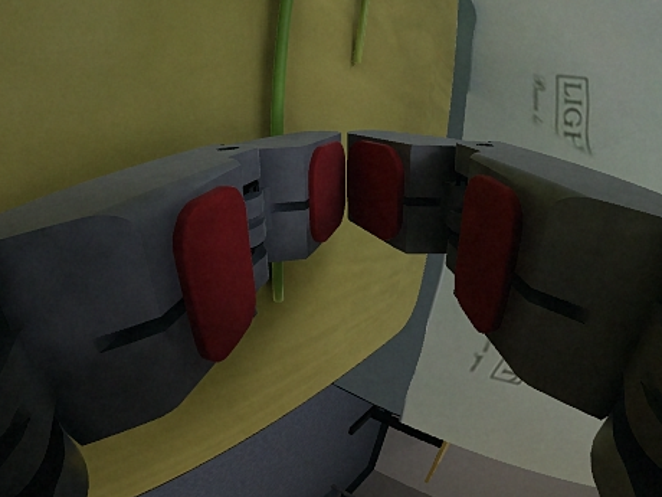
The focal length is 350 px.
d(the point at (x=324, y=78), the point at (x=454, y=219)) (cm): 9.4
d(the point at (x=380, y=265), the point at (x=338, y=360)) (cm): 7.3
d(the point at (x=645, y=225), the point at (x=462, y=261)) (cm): 4.3
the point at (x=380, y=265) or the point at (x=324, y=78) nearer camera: point at (x=324, y=78)
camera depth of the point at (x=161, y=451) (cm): 12.0
